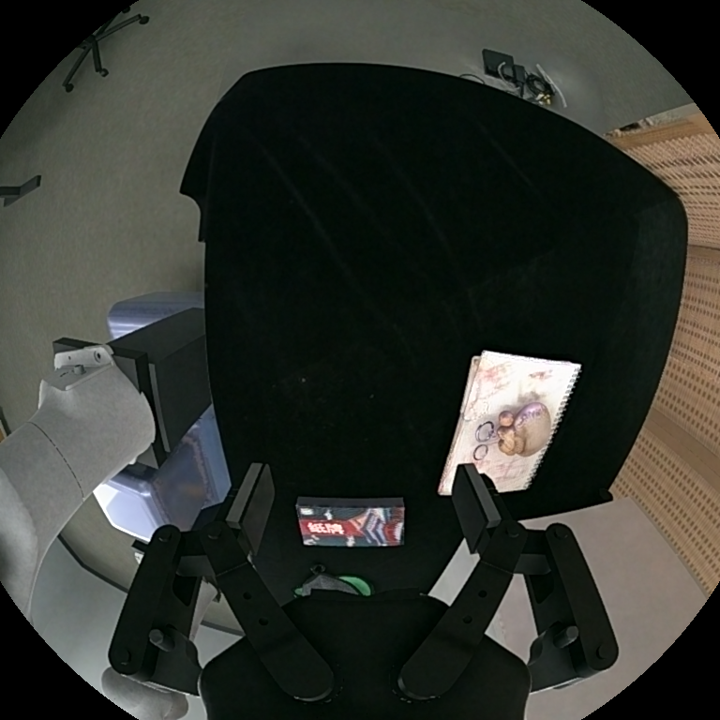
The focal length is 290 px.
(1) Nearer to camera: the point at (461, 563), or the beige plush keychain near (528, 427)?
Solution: beige plush keychain near (528, 427)
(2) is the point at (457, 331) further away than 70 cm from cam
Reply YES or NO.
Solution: NO
